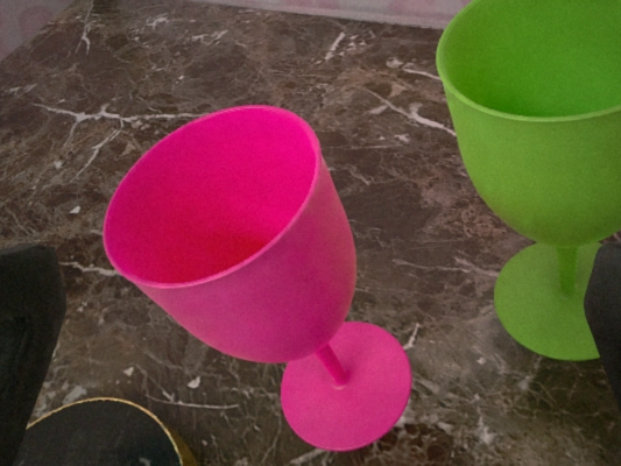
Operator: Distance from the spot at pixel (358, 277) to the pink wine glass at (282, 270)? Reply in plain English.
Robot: 0.183 meters or so.
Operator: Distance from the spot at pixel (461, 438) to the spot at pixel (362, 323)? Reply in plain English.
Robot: 0.086 meters or so.
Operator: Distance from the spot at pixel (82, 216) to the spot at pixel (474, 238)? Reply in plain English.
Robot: 0.330 meters or so.
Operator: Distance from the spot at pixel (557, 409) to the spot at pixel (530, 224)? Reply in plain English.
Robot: 0.112 meters or so.
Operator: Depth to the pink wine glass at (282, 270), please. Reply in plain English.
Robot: 0.186 meters from the camera.
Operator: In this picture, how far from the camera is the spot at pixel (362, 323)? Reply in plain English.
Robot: It's roughly 0.341 meters from the lens.
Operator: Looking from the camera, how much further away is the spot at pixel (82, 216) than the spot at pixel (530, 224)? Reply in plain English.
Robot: 0.284 meters behind.
